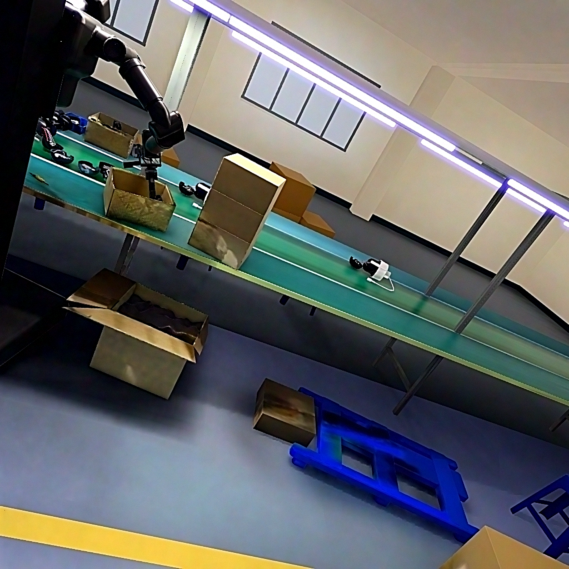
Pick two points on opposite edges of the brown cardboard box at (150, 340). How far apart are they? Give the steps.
Physical span ≈ 59.4 cm
Opposite edges: (77, 307), (195, 361)
Apparent span = √((195 − 77)² + (361 − 307)²) = 130 px
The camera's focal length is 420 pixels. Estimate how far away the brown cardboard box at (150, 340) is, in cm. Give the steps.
Depth = focal length × physical span / apparent span = 420 × 59.4 / 130 = 191.9 cm
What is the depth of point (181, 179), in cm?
291.3
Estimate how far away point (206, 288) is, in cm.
345.1
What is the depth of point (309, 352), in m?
3.344
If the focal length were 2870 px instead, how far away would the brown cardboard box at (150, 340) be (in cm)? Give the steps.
Depth = focal length × physical span / apparent span = 2870 × 59.4 / 130 = 1311.4 cm
